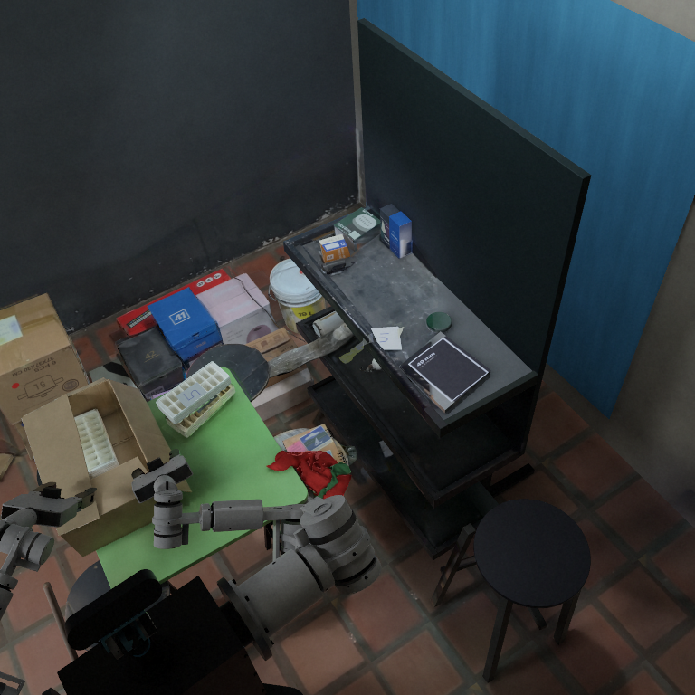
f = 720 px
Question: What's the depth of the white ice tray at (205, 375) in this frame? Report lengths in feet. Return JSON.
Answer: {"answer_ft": 8.2}

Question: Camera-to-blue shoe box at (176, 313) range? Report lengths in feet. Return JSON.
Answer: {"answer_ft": 10.9}

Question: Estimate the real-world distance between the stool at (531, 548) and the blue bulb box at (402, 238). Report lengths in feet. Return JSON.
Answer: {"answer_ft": 3.5}

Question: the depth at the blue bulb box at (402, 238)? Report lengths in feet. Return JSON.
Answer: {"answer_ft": 7.9}

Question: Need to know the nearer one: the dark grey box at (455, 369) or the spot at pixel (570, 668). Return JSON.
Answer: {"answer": "dark grey box at (455, 369)"}

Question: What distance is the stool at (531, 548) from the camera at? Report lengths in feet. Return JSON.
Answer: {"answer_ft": 7.1}

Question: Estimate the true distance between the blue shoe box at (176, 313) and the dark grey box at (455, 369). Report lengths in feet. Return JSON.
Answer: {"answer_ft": 5.4}

